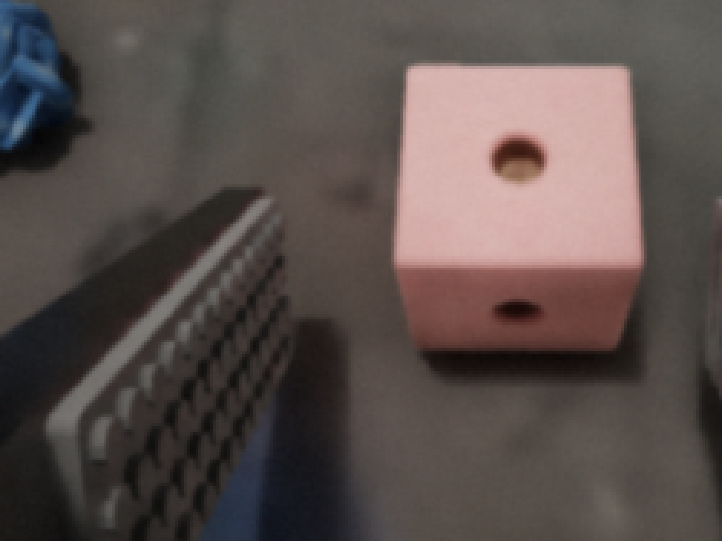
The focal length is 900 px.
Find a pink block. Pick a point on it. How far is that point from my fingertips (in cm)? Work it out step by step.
Where the fingertips would meet: at (500, 277), depth ≈ 11.2 cm
Pink block: at (490, 176), depth ≈ 11.0 cm
Forward = object depth - fingertip depth = 11.0 - 11.2 = -0.2 cm
Right of the fingertips ≈ -0.1 cm
Down from the fingertips ≈ -1.2 cm
Distance = √(forward² + right² + down²) = √((-0.2)² + (-0.1)² + (-1.2)²) = 1.2 cm
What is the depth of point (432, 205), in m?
0.108
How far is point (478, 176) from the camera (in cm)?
11.0
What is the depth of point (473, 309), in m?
0.116
